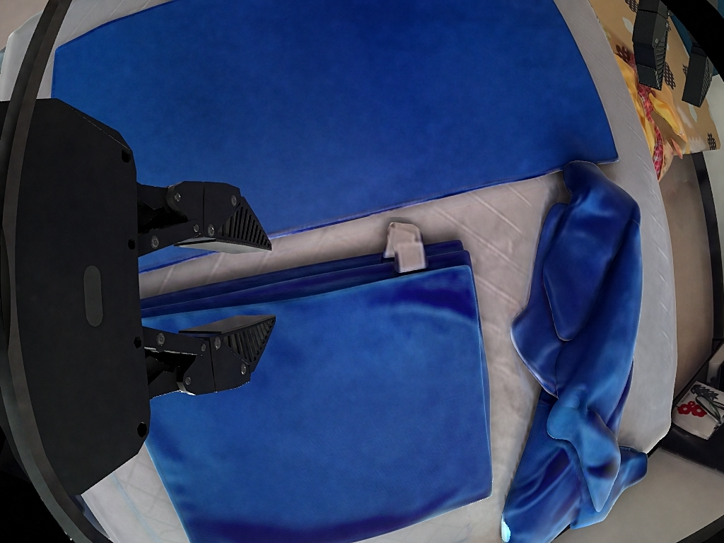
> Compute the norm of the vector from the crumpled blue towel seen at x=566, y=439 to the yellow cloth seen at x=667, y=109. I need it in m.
1.118 m
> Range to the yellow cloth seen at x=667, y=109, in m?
0.713 m
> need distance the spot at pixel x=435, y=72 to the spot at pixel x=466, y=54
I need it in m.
0.057 m
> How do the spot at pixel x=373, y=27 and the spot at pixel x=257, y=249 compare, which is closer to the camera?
The spot at pixel x=257, y=249
